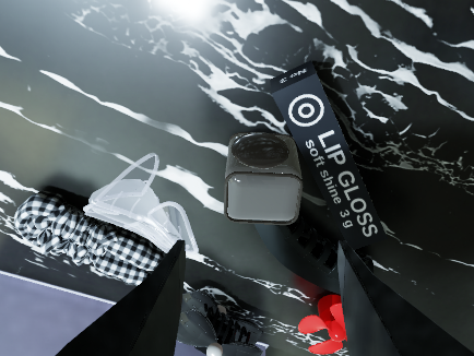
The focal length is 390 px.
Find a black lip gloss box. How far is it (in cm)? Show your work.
Position in the image: (313, 105)
Opposite edges: (308, 167), (349, 149)
Apparent size = sqrt((349 - 308)**2 + (167 - 149)**2) = 45 px
Real size ~ 2.4 cm
Depth = focal length * real size / apparent size = 390 * 2.4 / 45 = 20.8 cm
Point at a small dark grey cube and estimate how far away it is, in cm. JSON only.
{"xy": [261, 166], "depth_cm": 19.3}
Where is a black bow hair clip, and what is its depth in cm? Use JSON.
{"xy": [204, 332], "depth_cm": 26.4}
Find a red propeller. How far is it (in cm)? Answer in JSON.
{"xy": [329, 301], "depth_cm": 29.1}
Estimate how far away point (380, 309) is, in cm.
11.7
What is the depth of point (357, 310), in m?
0.135
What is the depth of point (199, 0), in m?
0.192
